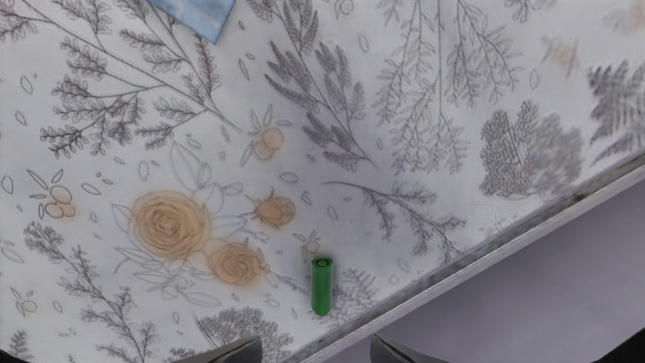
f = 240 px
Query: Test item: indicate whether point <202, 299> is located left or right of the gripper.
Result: left
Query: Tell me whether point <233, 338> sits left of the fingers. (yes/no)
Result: yes
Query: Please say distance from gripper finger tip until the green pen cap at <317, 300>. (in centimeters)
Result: roughly 3.2 centimeters
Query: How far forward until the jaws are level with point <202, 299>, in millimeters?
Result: roughly 34 millimeters
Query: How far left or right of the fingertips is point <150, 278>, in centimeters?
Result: left: 9.3 centimeters
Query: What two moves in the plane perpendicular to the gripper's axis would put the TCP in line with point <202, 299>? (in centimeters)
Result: left: 6.8 centimeters; down: 1.6 centimeters
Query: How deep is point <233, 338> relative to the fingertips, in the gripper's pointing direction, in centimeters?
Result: roughly 3.4 centimeters
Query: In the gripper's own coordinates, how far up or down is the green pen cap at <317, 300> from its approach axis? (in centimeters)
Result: down: 1.2 centimeters
